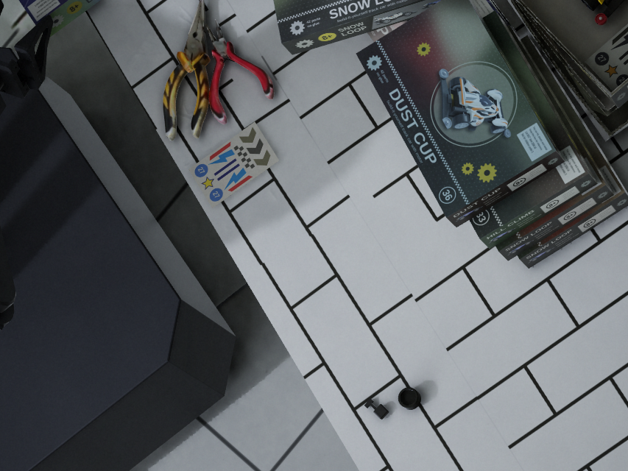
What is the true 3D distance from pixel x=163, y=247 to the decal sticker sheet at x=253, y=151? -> about 65 centimeters
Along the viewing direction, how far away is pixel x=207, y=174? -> about 325 centimeters
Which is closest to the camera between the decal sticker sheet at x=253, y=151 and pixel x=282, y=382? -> the decal sticker sheet at x=253, y=151
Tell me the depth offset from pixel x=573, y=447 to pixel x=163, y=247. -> about 85 centimeters
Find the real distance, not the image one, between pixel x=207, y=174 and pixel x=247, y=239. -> about 10 centimeters
